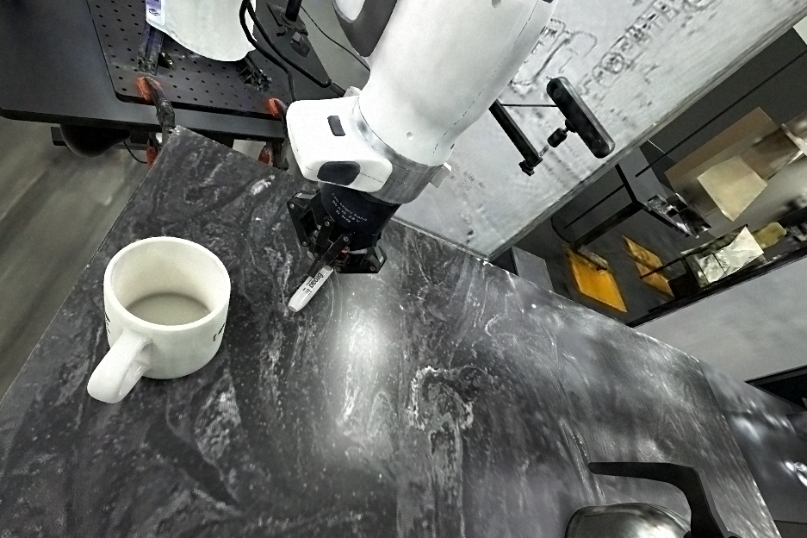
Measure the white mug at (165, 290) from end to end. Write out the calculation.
Actual span ~ 13.1 cm
Edge pixels: (152, 378), (174, 237)
Span in pixels = sqrt((174 - 152)**2 + (378 - 237)**2) = 143 px
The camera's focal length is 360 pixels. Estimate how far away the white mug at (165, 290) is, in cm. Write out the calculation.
Distance = focal length * actual span / span in pixels = 360 * 13.1 / 143 = 33.0 cm
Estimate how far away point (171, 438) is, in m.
0.329
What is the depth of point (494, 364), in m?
0.577
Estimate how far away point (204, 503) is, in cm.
31.8
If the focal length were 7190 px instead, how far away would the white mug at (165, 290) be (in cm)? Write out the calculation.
Distance = focal length * actual span / span in pixels = 7190 * 13.1 / 143 = 658.7 cm
